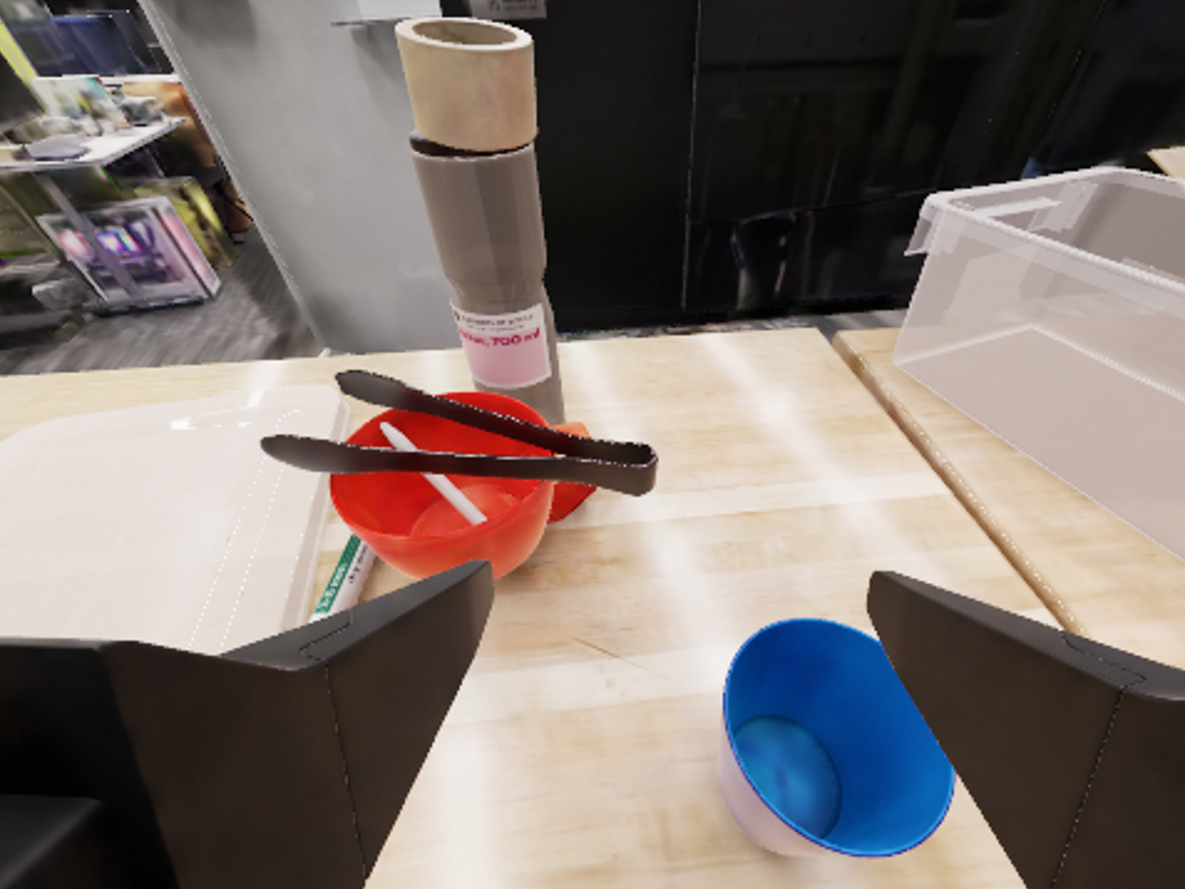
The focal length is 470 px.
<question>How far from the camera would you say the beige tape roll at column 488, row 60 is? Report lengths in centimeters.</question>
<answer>21.9 cm</answer>
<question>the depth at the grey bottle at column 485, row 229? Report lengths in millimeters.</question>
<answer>277 mm</answer>
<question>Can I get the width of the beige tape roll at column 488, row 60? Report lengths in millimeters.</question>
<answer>61 mm</answer>
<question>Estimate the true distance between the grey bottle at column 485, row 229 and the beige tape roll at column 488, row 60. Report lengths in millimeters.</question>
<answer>77 mm</answer>
